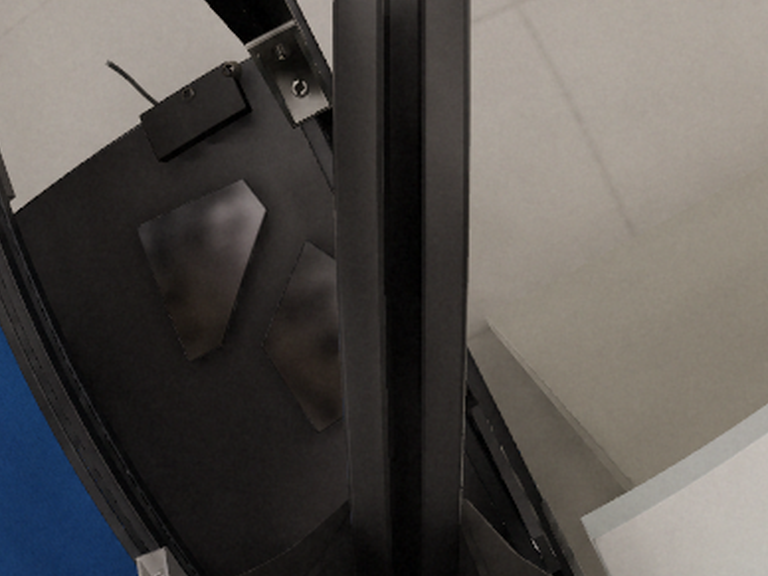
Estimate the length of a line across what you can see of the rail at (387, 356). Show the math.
True span ≈ 1.9 cm
Opposite edges: (340, 356), (466, 356)
Span in the image = 466 − 340 = 126 px
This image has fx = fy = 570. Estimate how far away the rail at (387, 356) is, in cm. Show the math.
Depth = focal length × true span ÷ span in the image = 570 × 1.9 ÷ 126 = 8.6 cm
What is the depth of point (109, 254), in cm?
22.9
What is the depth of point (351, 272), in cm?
8.3
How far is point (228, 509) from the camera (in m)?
0.241
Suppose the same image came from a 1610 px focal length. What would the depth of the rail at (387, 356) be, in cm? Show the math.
Depth = focal length × true span ÷ span in the image = 1610 × 1.9 ÷ 126 = 24.3 cm
